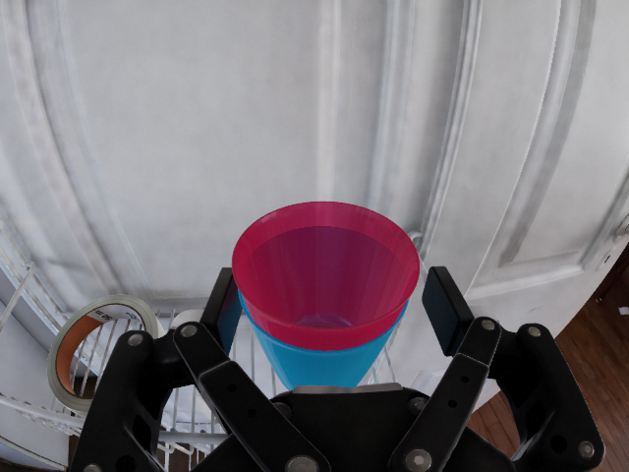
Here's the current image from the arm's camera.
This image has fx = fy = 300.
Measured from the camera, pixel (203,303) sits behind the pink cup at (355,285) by 6.5 cm.
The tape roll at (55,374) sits 14.1 cm from the camera.
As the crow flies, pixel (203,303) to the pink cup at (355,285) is 13.6 cm.
